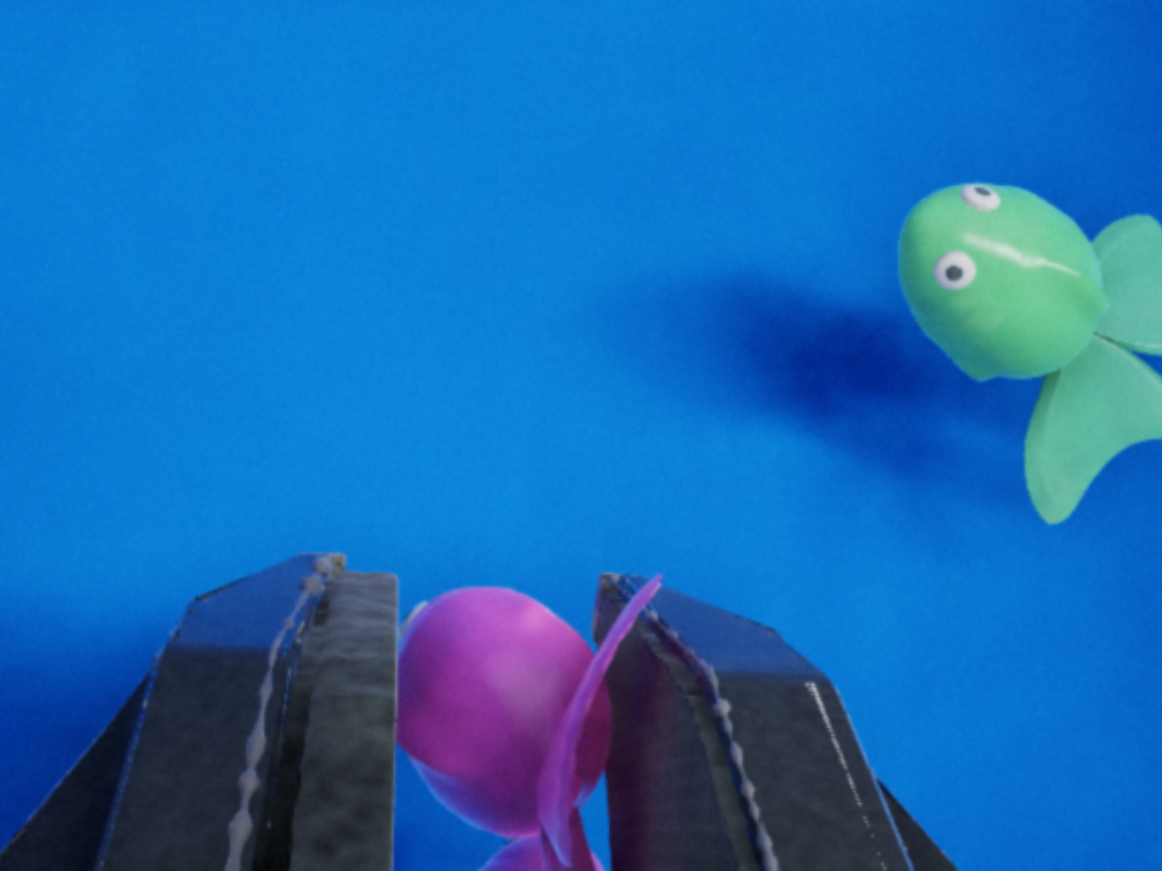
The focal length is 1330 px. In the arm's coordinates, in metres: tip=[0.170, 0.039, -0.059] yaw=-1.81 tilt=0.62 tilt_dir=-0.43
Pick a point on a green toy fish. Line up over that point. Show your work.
Green toy fish: pixel (989, 267)
Where the gripper would land: (422, 591)
Offset right in the picture: about 0.043 m
Offset up in the picture: about 0.030 m
Picture right, in the arm's axes = (cos(yaw), sin(yaw)) = (cos(-1.81), sin(-1.81)) = (-0.237, -0.972)
Picture up, in the arm's axes = (-sin(yaw), cos(yaw)) = (0.972, -0.237)
Move = offset right * picture right + offset up * picture up = 0.043 * (-0.237, -0.972) + 0.030 * (0.972, -0.237) = (0.019, -0.049) m
New position = tip + move = (0.170, 0.039) + (0.019, -0.049) = (0.189, -0.010) m
Distance to move = sqrt(0.019^2 + (-0.049)^2) = 0.053 m
Lined up already (within 0.02 m)? 0.053 >= 0.02, so no
